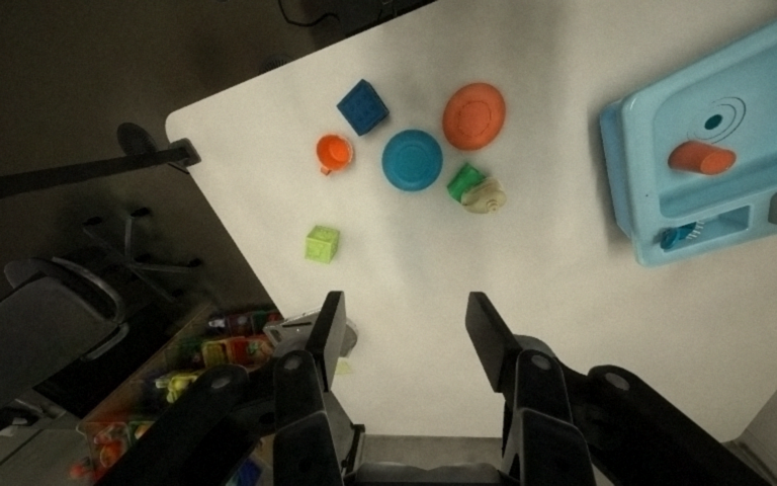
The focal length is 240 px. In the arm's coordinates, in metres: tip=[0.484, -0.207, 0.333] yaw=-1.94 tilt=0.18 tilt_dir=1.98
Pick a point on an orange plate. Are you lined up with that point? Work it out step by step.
Orange plate: pixel (476, 120)
Going straight down, the gripper lands at: (417, 170)
Offset right in the image ≈ 0.088 m
Offset up in the image ≈ 0.072 m
Image right, in the arm's axes = (cos(yaw), sin(yaw)) = (cos(-1.94), sin(-1.94)) = (-0.361, -0.933)
Image up, in the arm's axes = (-sin(yaw), cos(yaw)) = (0.933, -0.361)
Move = offset right * image right + offset up * image up = 0.088 * (-0.361, -0.933) + 0.072 * (0.933, -0.361) = (0.035, -0.108) m
Goal = tip + move = (0.484, -0.207) + (0.035, -0.108) = (0.519, -0.315) m
Length of the move = sqrt(0.035^2 + (-0.108)^2) = 0.114 m
Lined up (within 0.02 m)? 0.114 >= 0.02, so no
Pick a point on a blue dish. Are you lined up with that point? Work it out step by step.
Blue dish: pixel (415, 156)
Going straight down, the gripper lands at: (417, 170)
Offset right in the image ≈ -0.005 m
Offset up in the image ≈ 0.022 m
Image right, in the arm's axes = (cos(yaw), sin(yaw)) = (cos(-1.94), sin(-1.94)) = (-0.361, -0.933)
Image up, in the arm's axes = (-sin(yaw), cos(yaw)) = (0.933, -0.361)
Move = offset right * image right + offset up * image up = -0.005 * (-0.361, -0.933) + 0.022 * (0.933, -0.361) = (0.022, -0.003) m
Goal = tip + move = (0.484, -0.207) + (0.022, -0.003) = (0.506, -0.210) m
Length of the move = sqrt(0.022^2 + (-0.003)^2) = 0.022 m
Lined up (within 0.02 m)? 0.022 >= 0.02, so no
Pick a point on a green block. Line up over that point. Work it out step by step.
Green block: pixel (475, 176)
Going straight down, the gripper lands at: (417, 170)
Offset right in the image ≈ 0.091 m
Offset up in the image ≈ -0.006 m
Image right, in the arm's axes = (cos(yaw), sin(yaw)) = (cos(-1.94), sin(-1.94)) = (-0.361, -0.933)
Image up, in the arm's axes = (-sin(yaw), cos(yaw)) = (0.933, -0.361)
Move = offset right * image right + offset up * image up = 0.091 * (-0.361, -0.933) + (-0.006) * (0.933, -0.361) = (-0.038, -0.083) m
Goal = tip + move = (0.484, -0.207) + (-0.038, -0.083) = (0.446, -0.290) m
Length of the move = sqrt((-0.038)^2 + (-0.083)^2) = 0.091 m
Lined up to begin with (within 0.02 m)? 0.091 >= 0.02, so no
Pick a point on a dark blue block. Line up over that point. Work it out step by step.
Dark blue block: pixel (365, 101)
Going straight down, the gripper lands at: (417, 170)
Offset right in the image ≈ -0.082 m
Offset up in the image ≈ 0.097 m
Image right, in the arm's axes = (cos(yaw), sin(yaw)) = (cos(-1.94), sin(-1.94)) = (-0.361, -0.933)
Image up, in the arm's axes = (-sin(yaw), cos(yaw)) = (0.933, -0.361)
Move = offset right * image right + offset up * image up = -0.082 * (-0.361, -0.933) + 0.097 * (0.933, -0.361) = (0.120, 0.041) m
Goal = tip + move = (0.484, -0.207) + (0.120, 0.041) = (0.604, -0.166) m
Length of the move = sqrt(0.120^2 + 0.041^2) = 0.127 m
Lined up to begin with (within 0.02 m)? 0.127 >= 0.02, so no
